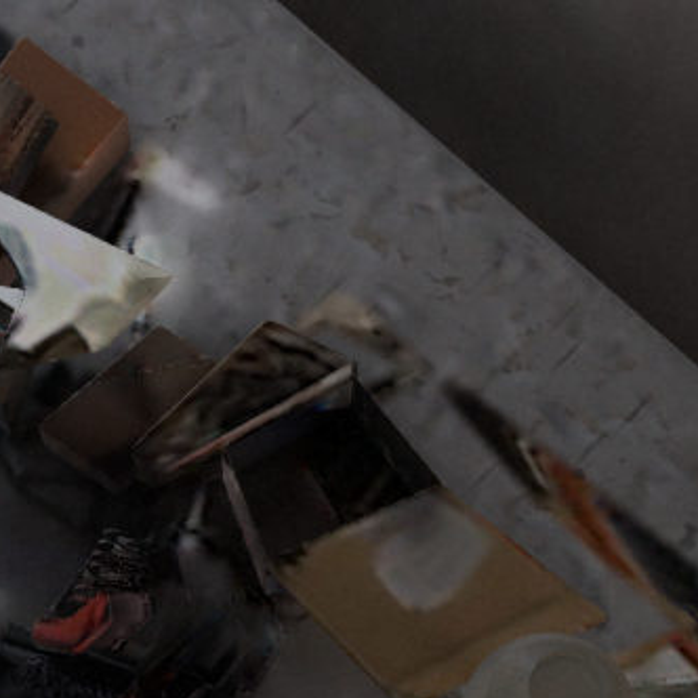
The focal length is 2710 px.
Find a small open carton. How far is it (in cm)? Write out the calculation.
Location: (299, 467)
Edges: (313, 615), (441, 485)
Size in pixels = sqrt((441 - 313)^2 + (615 - 485)^2) = 182 px
Physical size ≈ 7.5 cm
Distance from the camera = focal length * physical size / size in pixels = 2710 * 7.5 / 182 = 111.7 cm
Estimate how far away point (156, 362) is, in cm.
113.9
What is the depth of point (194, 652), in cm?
111.9
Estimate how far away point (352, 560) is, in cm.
109.8
